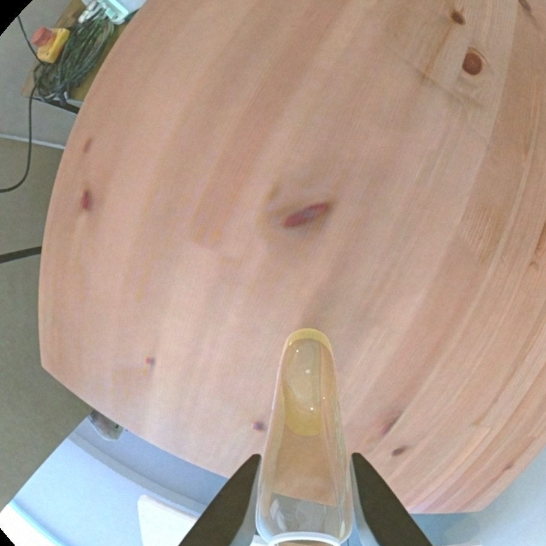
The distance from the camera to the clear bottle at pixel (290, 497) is 6 centimetres.
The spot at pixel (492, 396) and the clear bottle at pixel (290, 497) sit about 27 centimetres from each other.
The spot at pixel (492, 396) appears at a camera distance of 20 centimetres.
